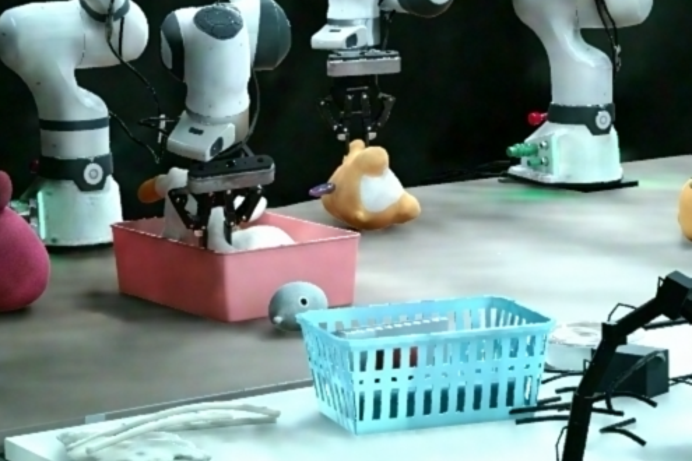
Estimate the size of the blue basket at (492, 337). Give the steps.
Real size: about 27.5 cm
Edges: (311, 374), (546, 354)
Size in the image = sqrt((546 - 311)^2 + (374 - 354)^2) = 236 px
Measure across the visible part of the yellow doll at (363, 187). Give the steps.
Real size: about 14.2 cm
Edges: (341, 165), (400, 224)
Size in the image = sqrt((400 - 341)^2 + (224 - 165)^2) = 83 px
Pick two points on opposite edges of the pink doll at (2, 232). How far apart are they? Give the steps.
Real size: about 19.8 cm
Edges: (0, 170), (6, 309)
Size in the image = sqrt((6 - 0)^2 + (309 - 170)^2) = 139 px
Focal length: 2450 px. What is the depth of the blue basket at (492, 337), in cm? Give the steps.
Distance from the camera = focal length * real size / size in the image = 2450 * 27.5 / 236 = 285.5 cm
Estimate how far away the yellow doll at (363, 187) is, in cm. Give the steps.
Distance from the camera = focal length * real size / size in the image = 2450 * 14.2 / 83 = 419.2 cm
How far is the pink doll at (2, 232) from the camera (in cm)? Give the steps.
Distance from the camera = focal length * real size / size in the image = 2450 * 19.8 / 139 = 349.0 cm
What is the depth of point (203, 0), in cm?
431.5
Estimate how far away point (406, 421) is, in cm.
281.2
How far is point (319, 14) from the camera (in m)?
4.441
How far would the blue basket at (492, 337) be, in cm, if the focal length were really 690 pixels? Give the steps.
Distance from the camera = focal length * real size / size in the image = 690 * 27.5 / 236 = 80.4 cm
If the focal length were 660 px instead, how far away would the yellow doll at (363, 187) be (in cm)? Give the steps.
Distance from the camera = focal length * real size / size in the image = 660 * 14.2 / 83 = 112.9 cm
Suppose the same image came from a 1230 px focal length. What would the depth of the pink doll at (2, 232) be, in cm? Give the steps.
Distance from the camera = focal length * real size / size in the image = 1230 * 19.8 / 139 = 175.2 cm
